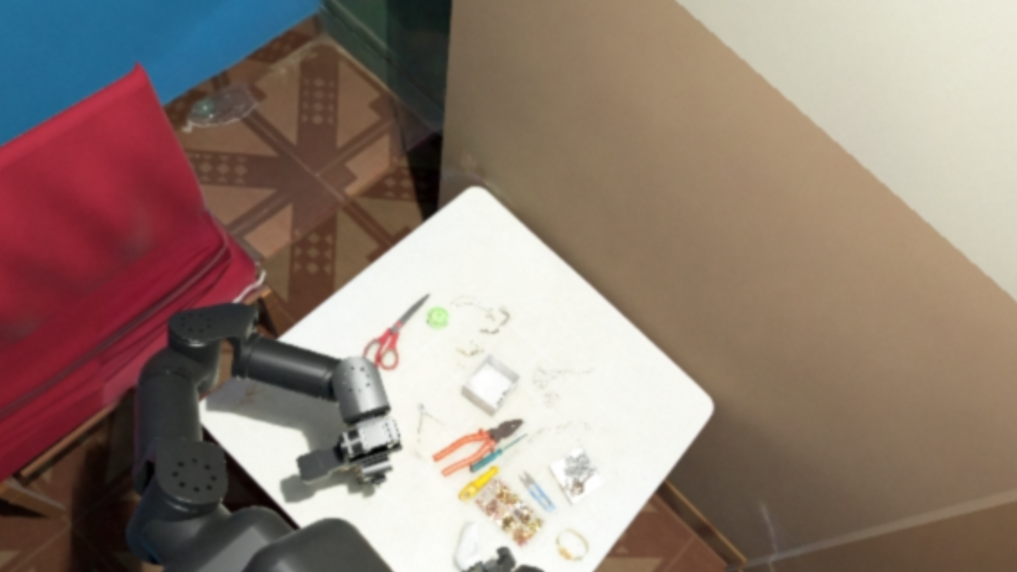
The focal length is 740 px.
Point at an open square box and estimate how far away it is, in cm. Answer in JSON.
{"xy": [490, 379], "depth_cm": 160.9}
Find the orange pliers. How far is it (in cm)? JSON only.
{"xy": [508, 431], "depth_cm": 155.9}
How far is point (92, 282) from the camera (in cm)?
149.0
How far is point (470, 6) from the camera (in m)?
1.41
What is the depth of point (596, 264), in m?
1.69
